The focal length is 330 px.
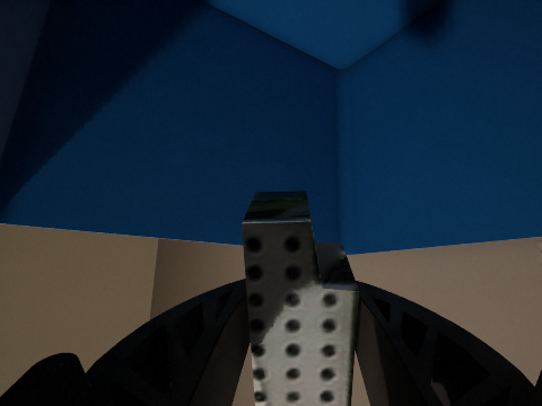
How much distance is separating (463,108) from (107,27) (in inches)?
13.37

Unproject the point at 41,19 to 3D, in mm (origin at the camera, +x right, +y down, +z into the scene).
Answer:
(-171, -138, 262)

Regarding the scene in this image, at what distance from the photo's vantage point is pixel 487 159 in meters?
0.290

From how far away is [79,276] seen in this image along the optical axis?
4.320ft

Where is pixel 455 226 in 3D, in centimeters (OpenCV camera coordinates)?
(17.7, 2.2, 31.0)

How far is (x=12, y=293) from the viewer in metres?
1.208

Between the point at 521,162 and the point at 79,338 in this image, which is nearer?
the point at 521,162

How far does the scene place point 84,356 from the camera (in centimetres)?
127.5

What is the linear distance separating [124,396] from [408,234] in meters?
0.340

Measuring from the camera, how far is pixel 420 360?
0.216 feet

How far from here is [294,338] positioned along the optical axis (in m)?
0.095

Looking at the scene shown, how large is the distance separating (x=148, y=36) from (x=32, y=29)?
4.23 inches

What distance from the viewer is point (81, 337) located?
1283 millimetres

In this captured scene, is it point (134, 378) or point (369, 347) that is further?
point (369, 347)

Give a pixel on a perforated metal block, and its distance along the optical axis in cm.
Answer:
(291, 352), 9.7 cm

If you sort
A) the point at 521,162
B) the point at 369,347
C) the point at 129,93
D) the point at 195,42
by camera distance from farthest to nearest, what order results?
the point at 195,42 → the point at 129,93 → the point at 521,162 → the point at 369,347

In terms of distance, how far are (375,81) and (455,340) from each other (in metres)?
0.400

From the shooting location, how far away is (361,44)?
41.6 centimetres
